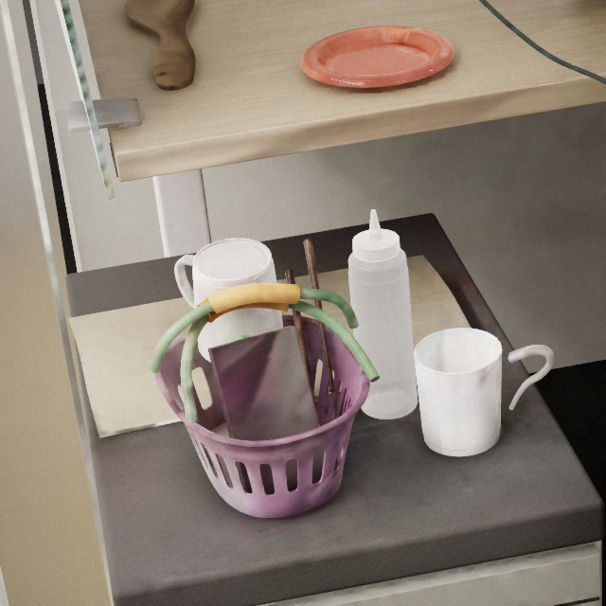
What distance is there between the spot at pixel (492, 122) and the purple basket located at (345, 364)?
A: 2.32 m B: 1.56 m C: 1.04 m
C
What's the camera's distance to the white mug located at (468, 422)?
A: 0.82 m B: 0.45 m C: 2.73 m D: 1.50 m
D
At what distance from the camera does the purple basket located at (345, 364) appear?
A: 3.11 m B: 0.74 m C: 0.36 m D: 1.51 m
D
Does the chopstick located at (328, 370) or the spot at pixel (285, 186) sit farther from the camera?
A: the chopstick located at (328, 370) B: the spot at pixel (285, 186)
B
